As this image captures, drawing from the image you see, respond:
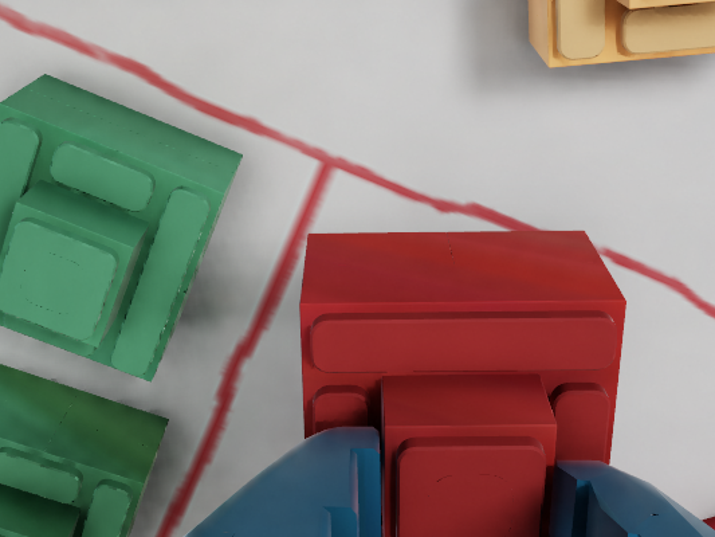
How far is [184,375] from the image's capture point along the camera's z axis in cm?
16.9

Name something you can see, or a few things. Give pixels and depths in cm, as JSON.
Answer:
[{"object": "green block", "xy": [94, 185], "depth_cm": 13.4}]

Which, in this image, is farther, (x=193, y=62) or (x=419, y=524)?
(x=193, y=62)

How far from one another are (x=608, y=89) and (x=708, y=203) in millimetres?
25

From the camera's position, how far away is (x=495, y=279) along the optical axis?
0.334ft

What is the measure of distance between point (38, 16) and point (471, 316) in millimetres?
87

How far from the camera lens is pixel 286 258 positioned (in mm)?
161

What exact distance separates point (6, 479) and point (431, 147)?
8.2cm

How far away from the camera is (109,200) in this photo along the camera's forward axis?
13.5 cm

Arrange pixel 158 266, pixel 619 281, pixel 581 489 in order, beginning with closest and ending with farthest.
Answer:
pixel 581 489 < pixel 158 266 < pixel 619 281

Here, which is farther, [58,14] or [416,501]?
[58,14]

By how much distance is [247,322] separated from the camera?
16.5 centimetres

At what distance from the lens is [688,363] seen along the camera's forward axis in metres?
0.17

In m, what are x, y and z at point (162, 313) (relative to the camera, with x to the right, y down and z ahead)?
(-0.027, 0.006, 0.141)

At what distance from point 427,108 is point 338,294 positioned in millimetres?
59

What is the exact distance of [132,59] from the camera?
0.15m

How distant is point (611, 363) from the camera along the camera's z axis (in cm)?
9.8

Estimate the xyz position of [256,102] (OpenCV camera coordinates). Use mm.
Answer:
(-15, -25, 151)
